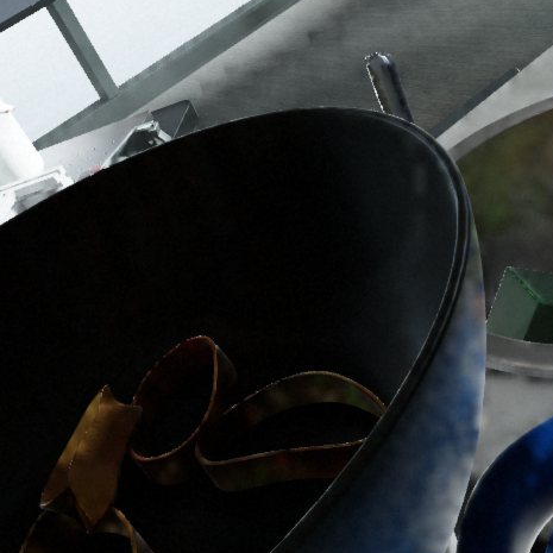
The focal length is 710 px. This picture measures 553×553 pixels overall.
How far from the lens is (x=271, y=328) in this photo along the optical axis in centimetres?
20.8

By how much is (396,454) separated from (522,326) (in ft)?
0.61

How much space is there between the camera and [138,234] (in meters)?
0.22

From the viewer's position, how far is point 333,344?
7.57 inches

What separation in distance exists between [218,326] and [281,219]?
4.0 cm

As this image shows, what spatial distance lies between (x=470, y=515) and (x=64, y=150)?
86.9cm

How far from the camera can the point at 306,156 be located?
185 mm

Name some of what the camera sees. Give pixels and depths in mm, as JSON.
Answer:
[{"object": "curled strip", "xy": [270, 401], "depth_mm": 182}]

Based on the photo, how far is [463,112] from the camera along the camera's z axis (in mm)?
1986

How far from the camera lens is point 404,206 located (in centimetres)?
15.9

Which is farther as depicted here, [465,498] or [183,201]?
[183,201]

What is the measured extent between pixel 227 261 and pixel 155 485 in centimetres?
6.8

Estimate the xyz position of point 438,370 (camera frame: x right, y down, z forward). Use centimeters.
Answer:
(2.0, 1.1, 8.7)

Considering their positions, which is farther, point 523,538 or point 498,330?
point 498,330

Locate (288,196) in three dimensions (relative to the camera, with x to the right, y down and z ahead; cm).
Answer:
(0.3, -2.2, 19.6)

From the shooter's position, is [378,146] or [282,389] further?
[282,389]

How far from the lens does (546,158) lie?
311mm

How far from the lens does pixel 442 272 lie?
0.15m
